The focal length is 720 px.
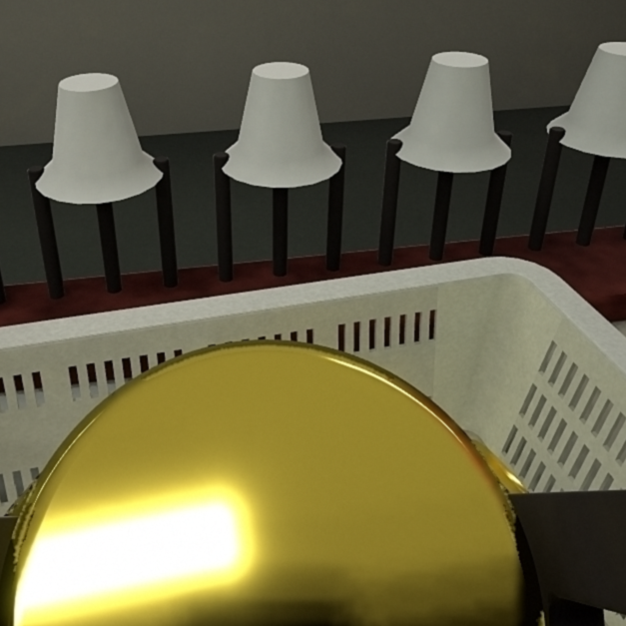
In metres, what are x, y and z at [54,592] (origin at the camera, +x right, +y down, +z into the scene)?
(-0.023, 0.024, 0.067)

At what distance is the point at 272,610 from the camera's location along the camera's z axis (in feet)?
0.220

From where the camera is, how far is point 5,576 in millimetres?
68

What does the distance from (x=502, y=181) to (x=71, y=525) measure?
643 mm

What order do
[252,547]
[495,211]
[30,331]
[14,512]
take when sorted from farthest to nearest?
1. [495,211]
2. [30,331]
3. [14,512]
4. [252,547]

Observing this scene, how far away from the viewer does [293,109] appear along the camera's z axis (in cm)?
55.5

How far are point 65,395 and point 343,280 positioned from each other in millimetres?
196

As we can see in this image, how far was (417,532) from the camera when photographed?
7.2 centimetres

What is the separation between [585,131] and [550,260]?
129mm

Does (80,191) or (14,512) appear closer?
(14,512)

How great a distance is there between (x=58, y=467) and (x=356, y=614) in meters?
0.031

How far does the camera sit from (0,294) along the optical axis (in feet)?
2.025

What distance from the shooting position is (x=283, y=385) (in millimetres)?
79

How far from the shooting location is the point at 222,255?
0.645m

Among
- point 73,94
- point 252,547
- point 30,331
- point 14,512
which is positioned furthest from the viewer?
point 73,94

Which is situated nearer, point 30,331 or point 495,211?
point 30,331

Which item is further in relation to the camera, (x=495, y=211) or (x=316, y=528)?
(x=495, y=211)

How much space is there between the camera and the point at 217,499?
0.072m

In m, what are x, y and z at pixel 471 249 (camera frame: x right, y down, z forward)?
(0.154, -0.066, 0.722)

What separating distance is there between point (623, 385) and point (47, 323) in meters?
0.342

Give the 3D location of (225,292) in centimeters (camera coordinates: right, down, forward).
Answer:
(-8.0, -2.1, 64.9)

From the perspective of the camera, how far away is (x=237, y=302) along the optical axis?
473 millimetres
